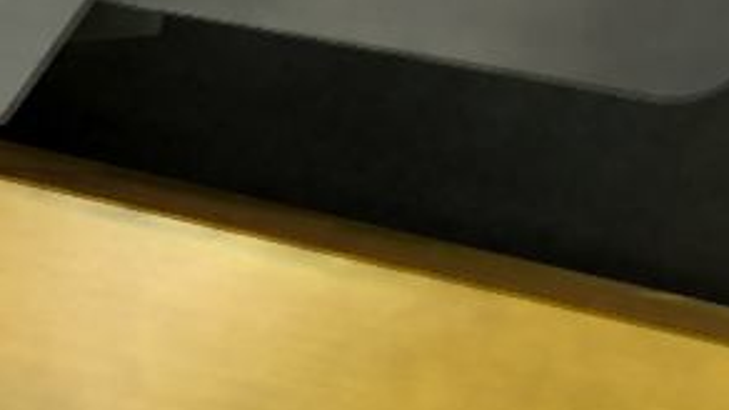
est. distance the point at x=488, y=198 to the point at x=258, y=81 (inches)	7.9
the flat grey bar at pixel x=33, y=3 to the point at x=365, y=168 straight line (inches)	29.9
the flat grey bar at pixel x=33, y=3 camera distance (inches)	10.9
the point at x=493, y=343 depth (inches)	11.3
